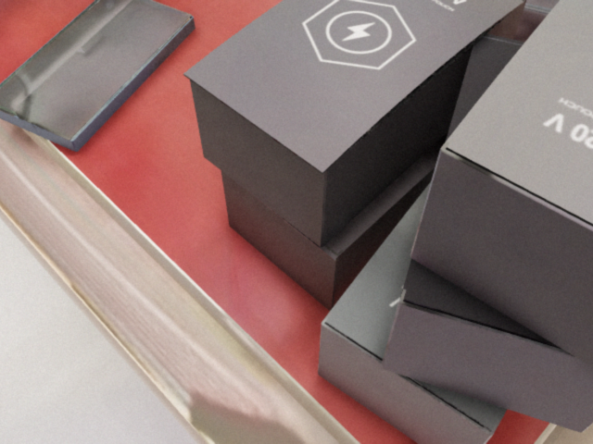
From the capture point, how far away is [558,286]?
23.2cm

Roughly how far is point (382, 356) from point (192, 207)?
203 mm

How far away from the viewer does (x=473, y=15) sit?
0.372 metres

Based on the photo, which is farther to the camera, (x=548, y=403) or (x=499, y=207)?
(x=548, y=403)

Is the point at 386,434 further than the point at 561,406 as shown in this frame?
Yes

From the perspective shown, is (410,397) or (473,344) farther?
(410,397)

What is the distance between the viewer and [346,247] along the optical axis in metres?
0.370

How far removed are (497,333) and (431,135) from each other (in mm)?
169

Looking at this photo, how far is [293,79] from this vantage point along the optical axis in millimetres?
341

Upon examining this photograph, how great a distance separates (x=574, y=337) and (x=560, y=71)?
0.331 feet

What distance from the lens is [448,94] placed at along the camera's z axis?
1.245ft

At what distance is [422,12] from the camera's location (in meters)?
0.371

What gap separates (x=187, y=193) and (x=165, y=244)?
0.153ft

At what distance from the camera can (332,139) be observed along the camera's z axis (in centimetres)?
31.9

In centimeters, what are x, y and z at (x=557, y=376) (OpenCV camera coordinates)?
(11.1, 6.6, 27.3)

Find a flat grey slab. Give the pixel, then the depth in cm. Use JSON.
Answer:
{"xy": [74, 80], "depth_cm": 53.0}

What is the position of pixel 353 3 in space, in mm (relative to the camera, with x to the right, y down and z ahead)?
(33, -128, 375)

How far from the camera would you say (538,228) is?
8.57 inches
